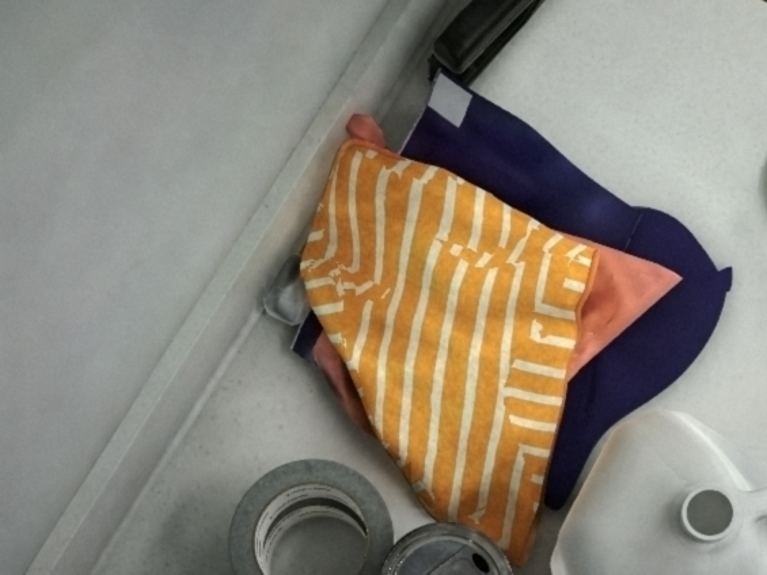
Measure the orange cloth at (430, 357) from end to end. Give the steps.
Physical size ≈ 20.8 cm
Opposite edges: (396, 465), (485, 191)
Size in the image = √((485 − 396)² + (465 − 191)²) = 288 px
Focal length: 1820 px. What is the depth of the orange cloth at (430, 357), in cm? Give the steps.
Depth = focal length × physical size / size in the image = 1820 × 20.8 / 288 = 131.4 cm
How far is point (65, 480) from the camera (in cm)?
121.1
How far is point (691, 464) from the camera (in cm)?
112.2
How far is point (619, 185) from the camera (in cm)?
140.9
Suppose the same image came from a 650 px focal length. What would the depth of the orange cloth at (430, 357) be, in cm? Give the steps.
Depth = focal length × physical size / size in the image = 650 × 20.8 / 288 = 46.9 cm
